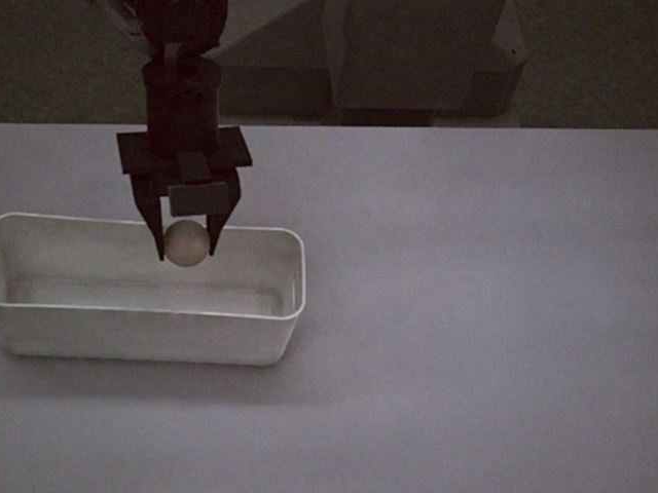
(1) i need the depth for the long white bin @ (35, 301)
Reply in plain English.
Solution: Looking through the camera, the long white bin @ (35, 301) is about 1.15 m away.
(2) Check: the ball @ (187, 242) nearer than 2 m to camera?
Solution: yes
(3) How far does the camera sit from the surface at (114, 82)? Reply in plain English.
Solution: The depth of the surface at (114, 82) is 2.13 m.
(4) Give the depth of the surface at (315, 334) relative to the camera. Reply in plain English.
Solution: The distance from the camera to the surface at (315, 334) comes out to 1.18 m.
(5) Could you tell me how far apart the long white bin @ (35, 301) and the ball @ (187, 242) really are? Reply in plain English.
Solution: The distance from the long white bin @ (35, 301) to the ball @ (187, 242) is 0.20 m.
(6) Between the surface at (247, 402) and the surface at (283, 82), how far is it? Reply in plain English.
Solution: The distance of the surface at (283, 82) from the surface at (247, 402) is about 0.73 m.
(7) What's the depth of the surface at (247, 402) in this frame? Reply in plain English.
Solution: The photo places the surface at (247, 402) at a depth of 1.13 m.
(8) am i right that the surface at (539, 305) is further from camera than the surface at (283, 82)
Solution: no
